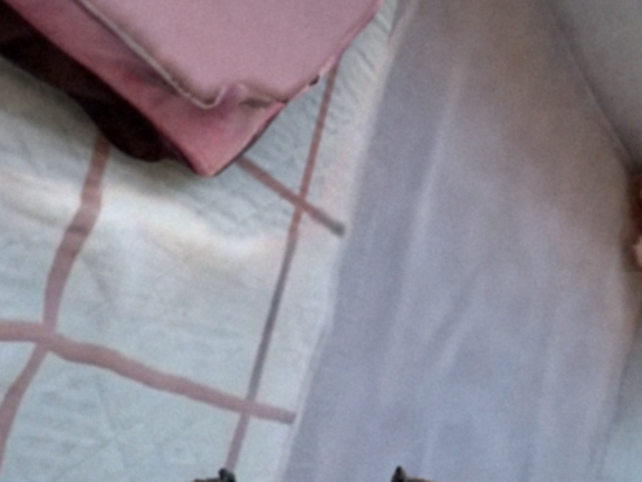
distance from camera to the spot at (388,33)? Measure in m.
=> That's 0.569 m.
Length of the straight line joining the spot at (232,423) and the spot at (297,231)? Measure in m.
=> Around 0.157 m, point to point.
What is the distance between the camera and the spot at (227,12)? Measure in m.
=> I'd estimate 0.333 m.
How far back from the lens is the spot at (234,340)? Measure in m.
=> Depth: 0.437 m.
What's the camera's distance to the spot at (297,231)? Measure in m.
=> I'd say 0.484 m.
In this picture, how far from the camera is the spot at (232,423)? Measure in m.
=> 0.438 m from the camera.
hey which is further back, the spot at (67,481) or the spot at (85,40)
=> That would be the spot at (67,481).
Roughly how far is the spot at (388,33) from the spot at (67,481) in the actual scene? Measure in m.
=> That's roughly 0.450 m.
